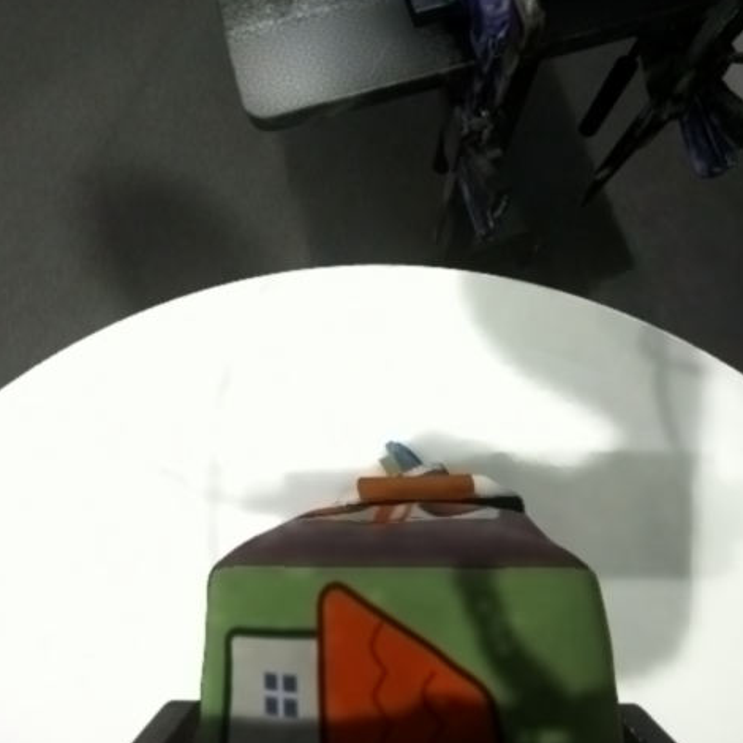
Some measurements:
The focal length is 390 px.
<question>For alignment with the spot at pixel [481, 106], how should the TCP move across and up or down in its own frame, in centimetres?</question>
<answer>right by 8.2 and up by 36.1</answer>
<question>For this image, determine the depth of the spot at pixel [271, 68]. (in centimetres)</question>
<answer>31.3</answer>
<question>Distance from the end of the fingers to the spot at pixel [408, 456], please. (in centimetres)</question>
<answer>20.6</answer>
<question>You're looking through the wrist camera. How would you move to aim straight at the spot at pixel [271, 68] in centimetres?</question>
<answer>left by 9.5 and up by 35.8</answer>
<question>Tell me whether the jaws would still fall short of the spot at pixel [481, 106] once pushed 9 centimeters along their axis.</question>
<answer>Yes</answer>
